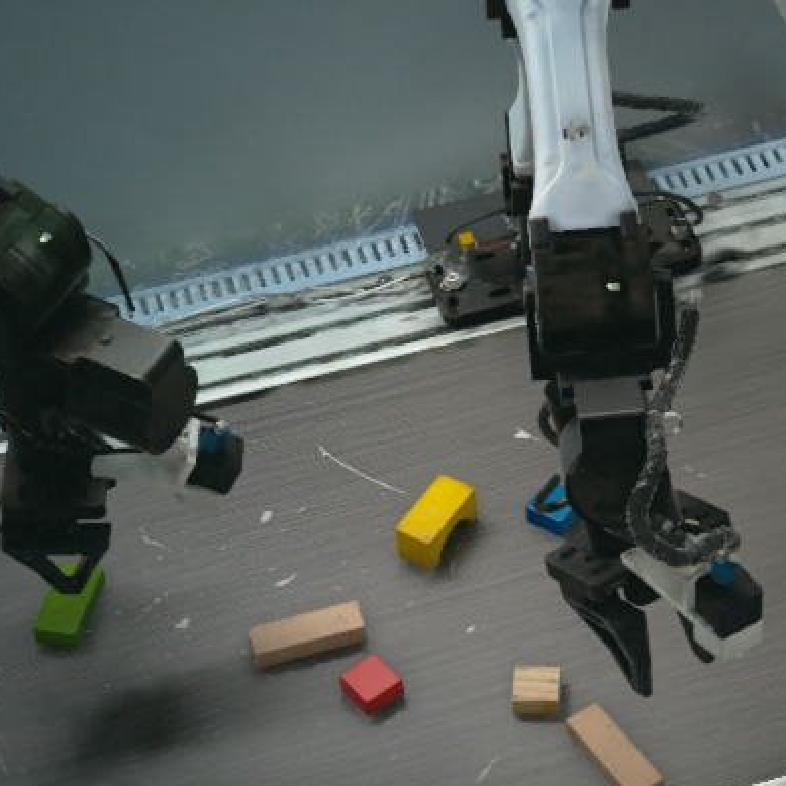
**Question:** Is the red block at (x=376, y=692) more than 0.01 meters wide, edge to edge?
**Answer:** Yes.

